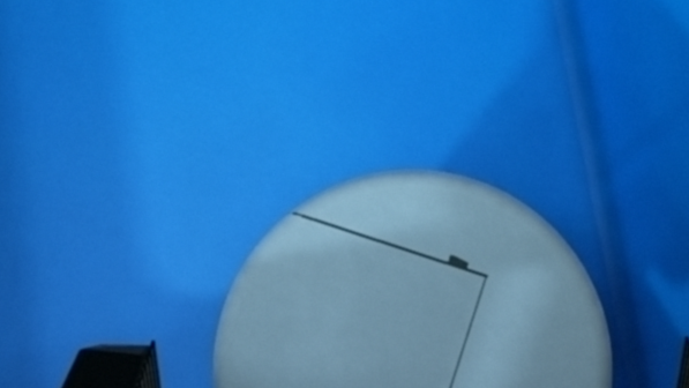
The left/right displacement of the spot at pixel <115, 246> relative to the tool tip is 60 mm to the left.
Looking through the camera, the spot at pixel <19, 236> is about 219 mm away.
The range from the camera to the spot at pixel <115, 246> is 219 mm.
